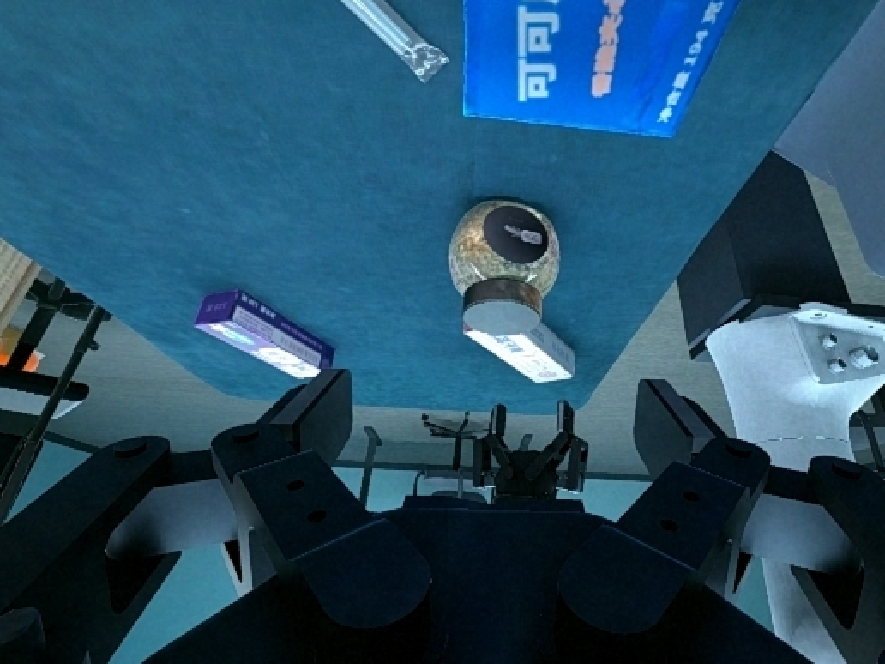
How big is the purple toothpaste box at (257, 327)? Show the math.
True span ≈ 19.2 cm
Edges: (202, 300), (332, 365)
Span in the image = sqrt((332 - 202)^2 + (365 - 300)^2) = 145 px
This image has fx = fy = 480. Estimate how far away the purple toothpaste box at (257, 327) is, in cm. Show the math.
Depth = focal length * true span / span in the image = 480 * 19.2 / 145 = 63.6 cm
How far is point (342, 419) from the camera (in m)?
0.135
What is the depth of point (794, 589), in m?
0.434
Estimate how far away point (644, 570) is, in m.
0.057
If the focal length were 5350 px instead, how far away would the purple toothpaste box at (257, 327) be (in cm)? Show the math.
Depth = focal length * true span / span in the image = 5350 * 19.2 / 145 = 708.4 cm
